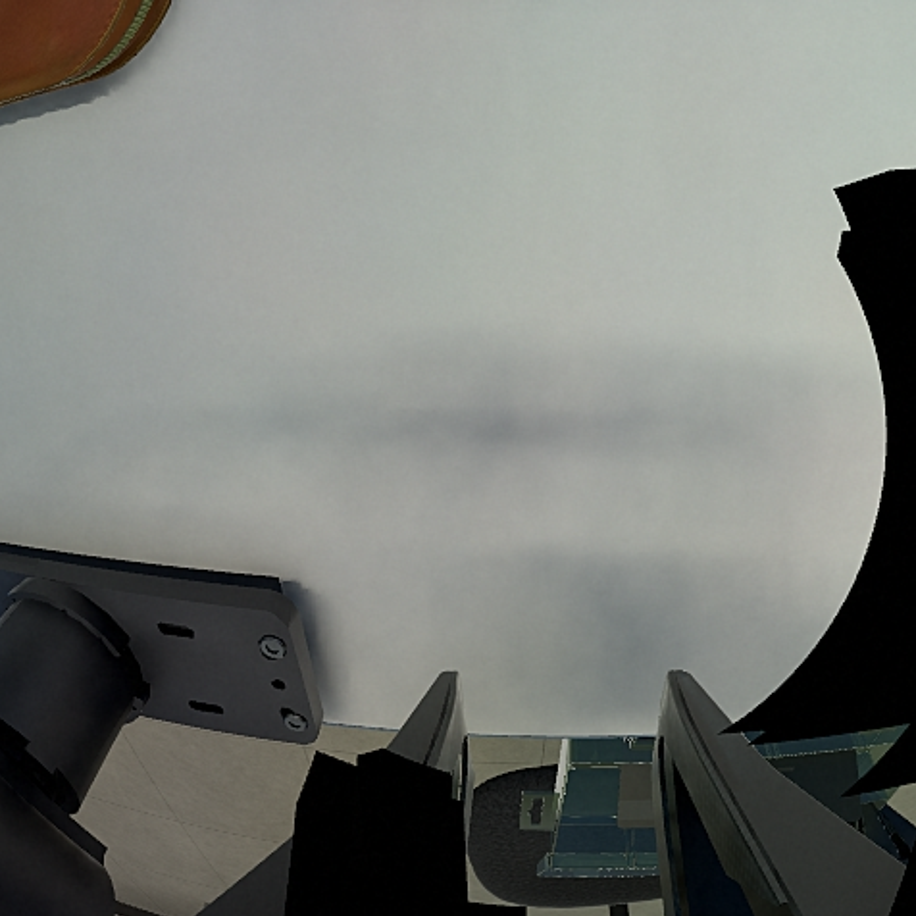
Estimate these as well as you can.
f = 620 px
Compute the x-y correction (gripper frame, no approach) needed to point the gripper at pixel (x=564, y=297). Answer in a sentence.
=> The alignment correction needed for pixel (x=564, y=297) in the end effector's frame is 0.003 m to the right and 0.056 m up.
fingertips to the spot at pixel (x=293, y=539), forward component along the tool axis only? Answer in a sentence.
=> The fingertips would come level with the spot at pixel (x=293, y=539) after a forward move of 0.078 m.
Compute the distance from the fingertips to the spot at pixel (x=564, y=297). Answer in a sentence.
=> The spot at pixel (x=564, y=297) lies roughly 0.098 m from the fingertips.
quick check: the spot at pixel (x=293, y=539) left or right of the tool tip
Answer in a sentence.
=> The side of the gripper that the spot at pixel (x=293, y=539) is on is the left.
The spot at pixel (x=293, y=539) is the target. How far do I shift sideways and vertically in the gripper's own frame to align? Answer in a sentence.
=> Aligning the claw with the spot at pixel (x=293, y=539) in the tool frame takes 0.083 m to the left and 0.019 m down.
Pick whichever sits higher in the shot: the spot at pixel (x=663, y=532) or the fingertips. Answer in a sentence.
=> In the shot, the spot at pixel (x=663, y=532) appears higher than the fingertips.
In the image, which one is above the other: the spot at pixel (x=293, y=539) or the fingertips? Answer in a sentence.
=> The spot at pixel (x=293, y=539) appears above the fingertips in the image.
